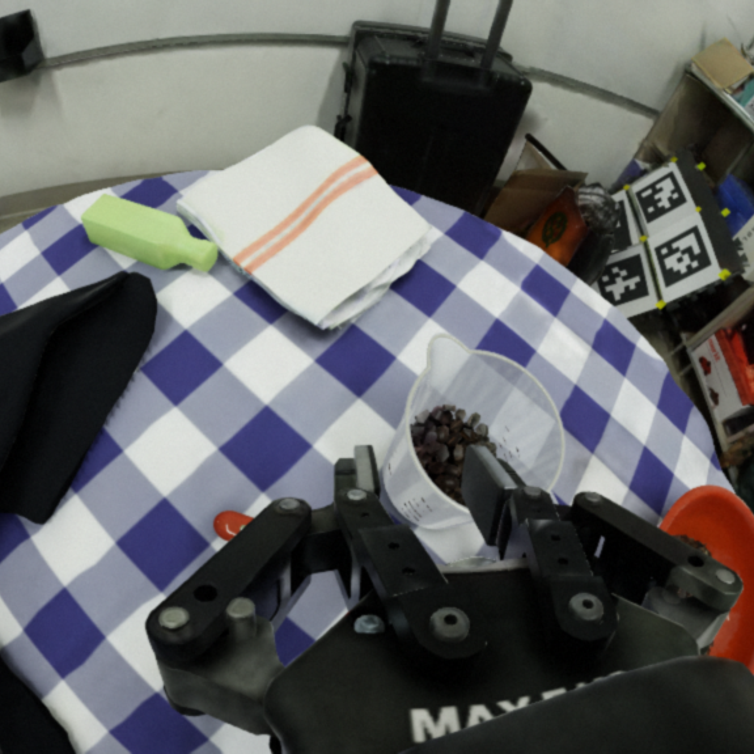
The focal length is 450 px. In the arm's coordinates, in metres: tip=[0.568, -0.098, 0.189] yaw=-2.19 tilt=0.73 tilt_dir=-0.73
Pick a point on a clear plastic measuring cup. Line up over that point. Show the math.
Clear plastic measuring cup: pixel (492, 386)
Going straight down, the gripper lands at: (366, 514)
Offset right in the image ≈ 0.058 m
Offset up in the image ≈ 0.058 m
Image right, in the arm's axes = (cos(yaw), sin(yaw)) = (cos(-2.19), sin(-2.19)) = (-0.580, -0.814)
Image up, in the arm's axes = (-sin(yaw), cos(yaw)) = (0.814, -0.580)
Move = offset right × image right + offset up × image up = 0.058 × (-0.580, -0.814) + 0.058 × (0.814, -0.580) = (0.014, -0.081) m
Goal = tip + move = (0.568, -0.098) + (0.014, -0.081) = (0.582, -0.179) m
Distance to move = √(0.014² + (-0.081)²) = 0.082 m
Lined up already (within 0.02 m)? 0.082 ≥ 0.02, so no
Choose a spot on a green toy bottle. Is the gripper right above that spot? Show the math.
Green toy bottle: pixel (121, 223)
Going straight down, the gripper lands at: (366, 514)
Offset right in the image ≈ -0.190 m
Offset up in the image ≈ 0.191 m
Image right, in the arm's axes = (cos(yaw), sin(yaw)) = (cos(-2.19), sin(-2.19)) = (-0.580, -0.814)
Image up, in the arm's axes = (-sin(yaw), cos(yaw)) = (0.814, -0.580)
Move = offset right × image right + offset up × image up = -0.190 × (-0.580, -0.814) + 0.191 × (0.814, -0.580) = (0.266, 0.044) m
Goal = tip + move = (0.568, -0.098) + (0.266, 0.044) = (0.834, -0.054) m
Distance to move = √(0.266² + 0.044²) = 0.270 m
Lined up (within 0.02 m)? 0.270 ≥ 0.02, so no
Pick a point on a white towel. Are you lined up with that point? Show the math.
White towel: pixel (301, 212)
Going straight down, the gripper lands at: (366, 514)
Offset right in the image ≈ -0.052 m
Offset up in the image ≈ 0.216 m
Image right, in the arm's axes = (cos(yaw), sin(yaw)) = (cos(-2.19), sin(-2.19)) = (-0.580, -0.814)
Image up, in the arm's axes = (-sin(yaw), cos(yaw)) = (0.814, -0.580)
Move = offset right × image right + offset up × image up = -0.052 × (-0.580, -0.814) + 0.216 × (0.814, -0.580) = (0.206, -0.083) m
Goal = tip + move = (0.568, -0.098) + (0.206, -0.083) = (0.774, -0.181) m
Distance to move = √(0.206² + (-0.083)²) = 0.222 m
Lined up (within 0.02 m)? 0.222 ≥ 0.02, so no
